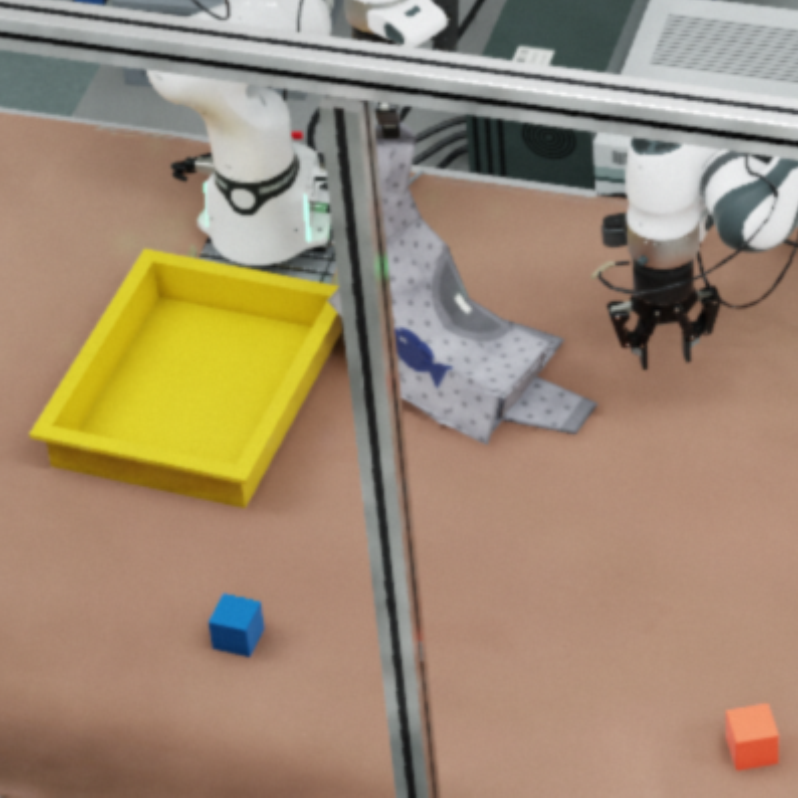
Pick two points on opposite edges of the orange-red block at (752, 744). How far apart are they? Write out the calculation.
Actual size ~ 7.1 cm
Edges: (746, 707), (757, 767)
Size in the image = sqrt((757 - 746)**2 + (767 - 707)**2) = 61 px
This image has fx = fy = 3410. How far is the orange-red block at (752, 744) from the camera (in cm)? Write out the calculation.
Depth = focal length * actual size / size in the image = 3410 * 7.1 / 61 = 396.9 cm
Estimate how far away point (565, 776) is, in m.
4.000
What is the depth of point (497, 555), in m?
4.270
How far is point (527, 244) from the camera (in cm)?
470.3
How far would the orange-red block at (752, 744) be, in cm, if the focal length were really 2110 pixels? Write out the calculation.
Depth = focal length * actual size / size in the image = 2110 * 7.1 / 61 = 245.6 cm
